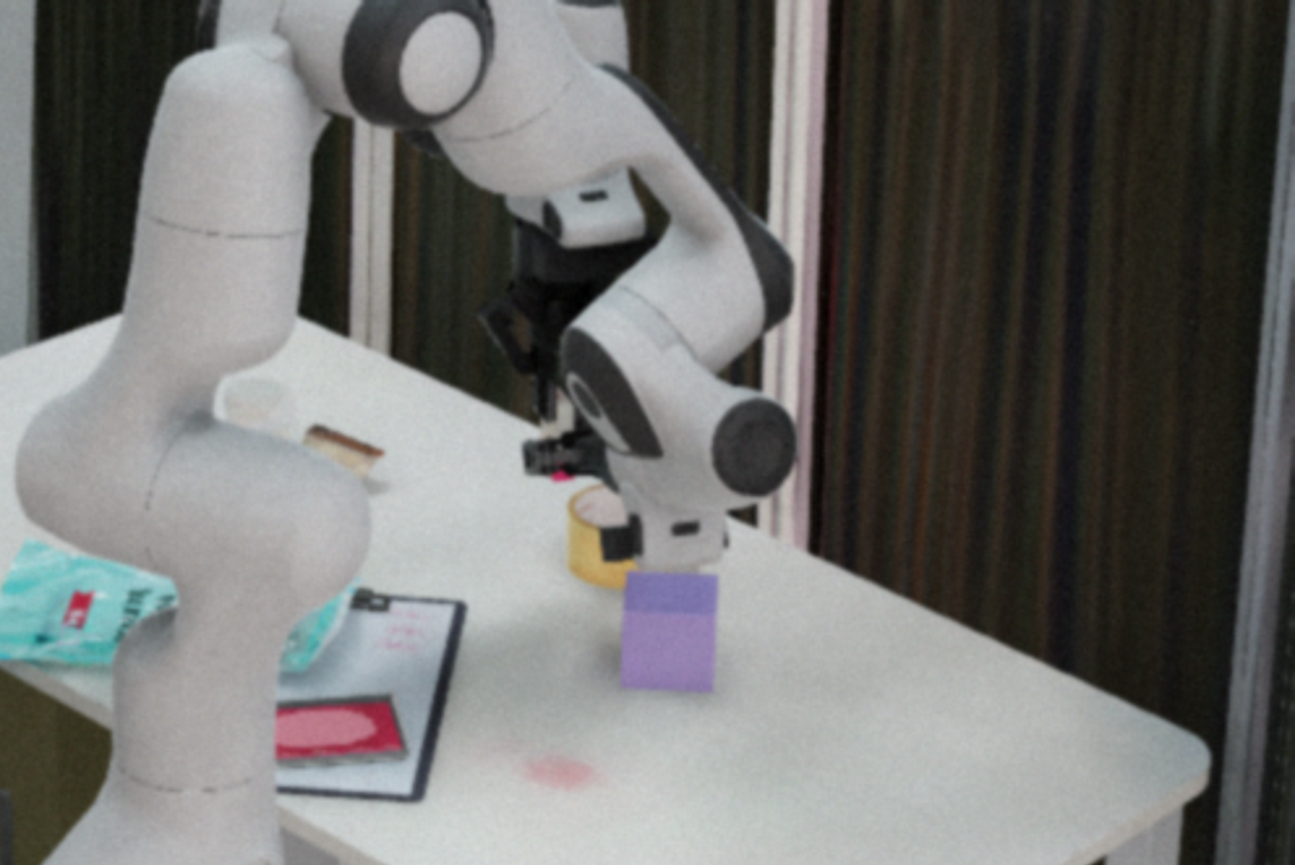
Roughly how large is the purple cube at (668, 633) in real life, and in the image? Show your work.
Real size ≈ 9.0 cm
Edges: (666, 689), (671, 572)
Size in pixels = √((671 − 666)² + (689 − 572)²) = 117 px
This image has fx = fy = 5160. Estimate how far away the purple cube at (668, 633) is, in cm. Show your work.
Depth = focal length × real size ÷ size in pixels = 5160 × 9.0 ÷ 117 = 396.9 cm
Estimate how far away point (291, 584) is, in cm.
333.0
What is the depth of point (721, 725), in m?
3.844
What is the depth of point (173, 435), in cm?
337.0
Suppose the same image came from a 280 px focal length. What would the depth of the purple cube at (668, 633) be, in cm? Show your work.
Depth = focal length × real size ÷ size in pixels = 280 × 9.0 ÷ 117 = 21.5 cm
